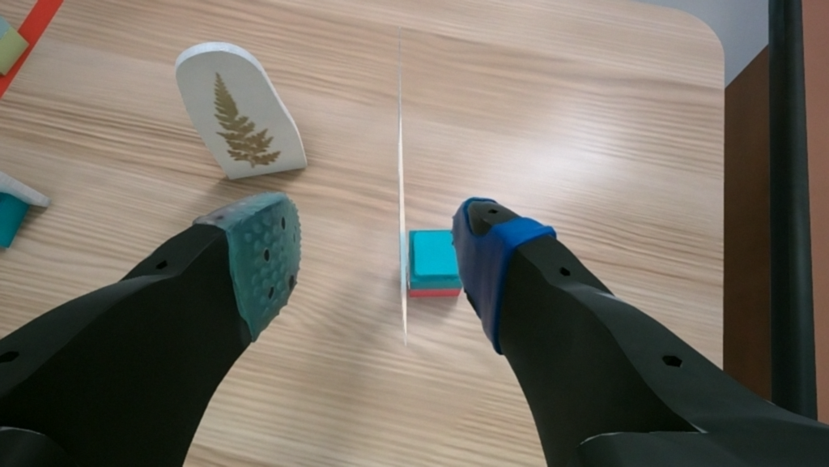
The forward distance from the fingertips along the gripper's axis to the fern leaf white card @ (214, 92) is 15.6 centimeters.
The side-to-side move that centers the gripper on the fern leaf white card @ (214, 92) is 10.0 centimeters left.
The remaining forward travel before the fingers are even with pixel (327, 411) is 5.9 centimeters.
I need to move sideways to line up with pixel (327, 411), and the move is 4.3 centimeters left.
